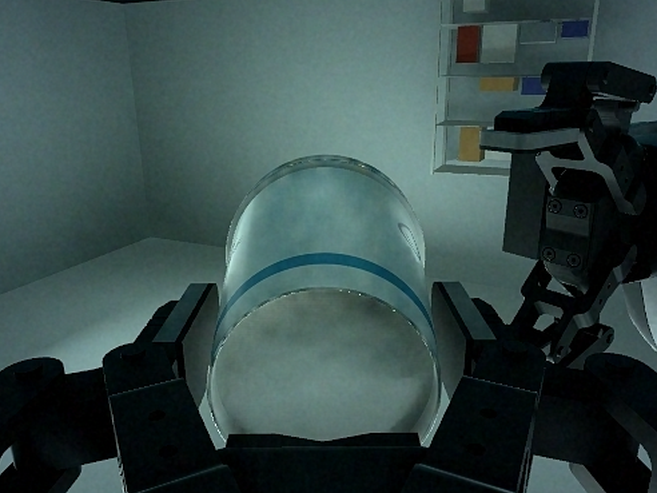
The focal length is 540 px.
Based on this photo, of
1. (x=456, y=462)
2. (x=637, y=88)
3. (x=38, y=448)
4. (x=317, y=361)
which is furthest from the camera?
(x=637, y=88)

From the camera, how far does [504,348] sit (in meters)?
0.108

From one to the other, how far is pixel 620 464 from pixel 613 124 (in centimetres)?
19.4

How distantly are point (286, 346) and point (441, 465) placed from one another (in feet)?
0.186

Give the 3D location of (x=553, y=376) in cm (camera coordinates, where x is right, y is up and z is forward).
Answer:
(4.6, -2.6, 11.0)

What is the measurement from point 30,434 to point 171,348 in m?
0.030

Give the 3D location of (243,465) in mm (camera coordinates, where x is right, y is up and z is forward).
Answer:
(-13, -32, 81)

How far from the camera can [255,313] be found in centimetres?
12.0

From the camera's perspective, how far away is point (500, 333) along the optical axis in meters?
0.128

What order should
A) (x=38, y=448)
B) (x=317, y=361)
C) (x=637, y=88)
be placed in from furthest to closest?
(x=637, y=88) → (x=317, y=361) → (x=38, y=448)

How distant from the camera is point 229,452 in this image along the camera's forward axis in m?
0.084

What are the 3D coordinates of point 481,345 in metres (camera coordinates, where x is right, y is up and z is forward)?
(0.033, -0.021, 0.117)

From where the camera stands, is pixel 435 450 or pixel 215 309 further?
pixel 215 309

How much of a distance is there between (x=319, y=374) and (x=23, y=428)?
5.9 centimetres

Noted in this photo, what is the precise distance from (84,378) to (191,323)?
0.082 ft

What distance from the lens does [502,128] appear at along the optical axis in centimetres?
20.3

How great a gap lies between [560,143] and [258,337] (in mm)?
145

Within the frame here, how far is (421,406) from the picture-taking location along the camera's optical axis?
0.418 ft

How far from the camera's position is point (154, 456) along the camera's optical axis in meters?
0.074

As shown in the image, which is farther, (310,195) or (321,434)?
(310,195)

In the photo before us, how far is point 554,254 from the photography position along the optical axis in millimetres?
254

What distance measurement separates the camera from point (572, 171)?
0.249 metres
